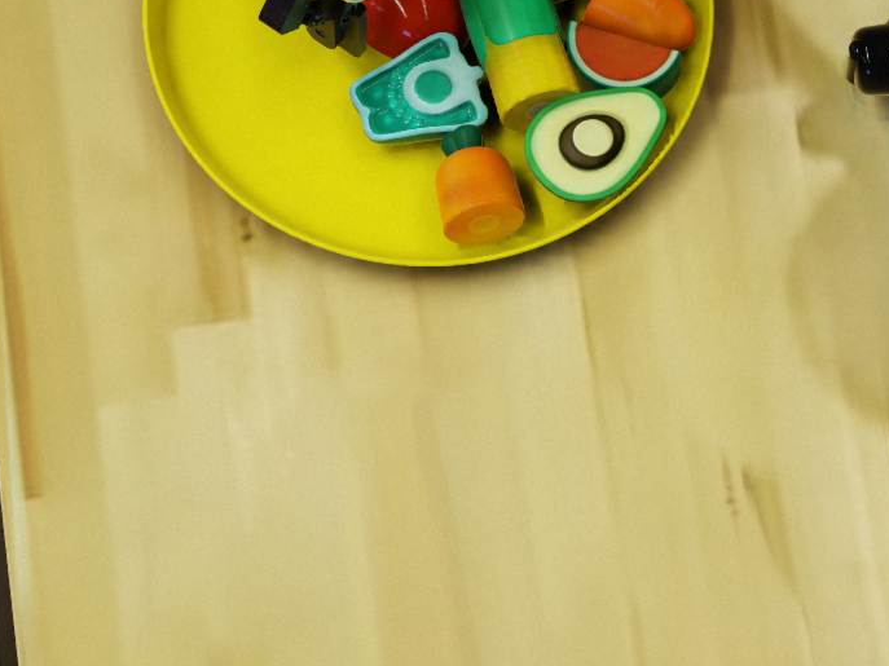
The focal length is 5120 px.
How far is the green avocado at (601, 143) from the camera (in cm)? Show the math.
Actual span ≈ 6.0 cm
Endpoints: (526, 159), (661, 132)
Span in pixels = √((661 − 526)² + (159 − 132)²) = 138 px
Depth = focal length × actual span ÷ span in pixels = 5120 × 6.0 ÷ 138 = 222.6 cm
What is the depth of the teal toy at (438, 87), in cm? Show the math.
Actual span ≈ 5.7 cm
Endpoints: (362, 121), (481, 69)
Span in pixels = √((481 − 362)² + (121 − 69)²) = 130 px
Depth = focal length × actual span ÷ span in pixels = 5120 × 5.7 ÷ 130 = 224.5 cm
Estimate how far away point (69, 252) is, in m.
2.207
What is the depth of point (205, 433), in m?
2.170
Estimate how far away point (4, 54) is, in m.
2.250
